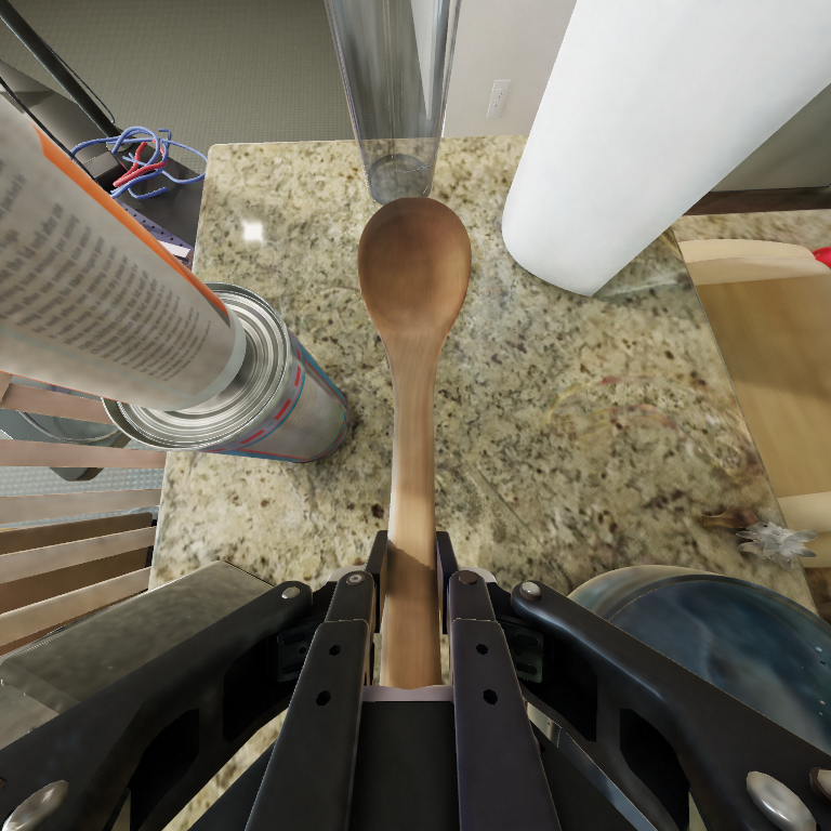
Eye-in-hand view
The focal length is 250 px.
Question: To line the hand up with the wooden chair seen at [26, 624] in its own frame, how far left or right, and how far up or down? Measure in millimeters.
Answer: 317 mm left, 102 mm down

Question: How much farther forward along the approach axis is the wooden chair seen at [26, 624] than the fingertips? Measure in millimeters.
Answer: 85 mm

